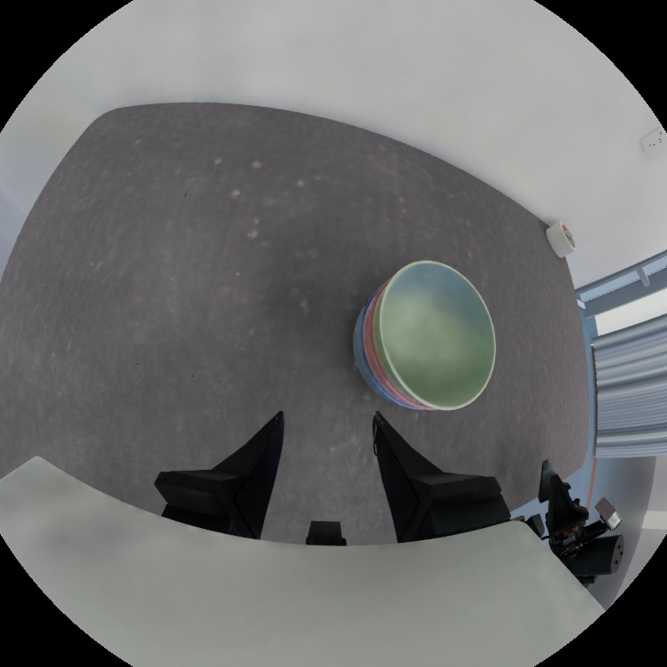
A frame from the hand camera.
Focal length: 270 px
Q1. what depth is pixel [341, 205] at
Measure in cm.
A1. Approximately 37.9 centimetres.

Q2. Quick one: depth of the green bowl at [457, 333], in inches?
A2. About 11.8 inches from the camera.

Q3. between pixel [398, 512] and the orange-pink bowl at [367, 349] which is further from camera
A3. The orange-pink bowl at [367, 349], by depth.

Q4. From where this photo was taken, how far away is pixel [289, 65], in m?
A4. 0.308 metres or so.

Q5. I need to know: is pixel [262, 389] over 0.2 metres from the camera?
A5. yep

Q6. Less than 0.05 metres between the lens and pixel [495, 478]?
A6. nope

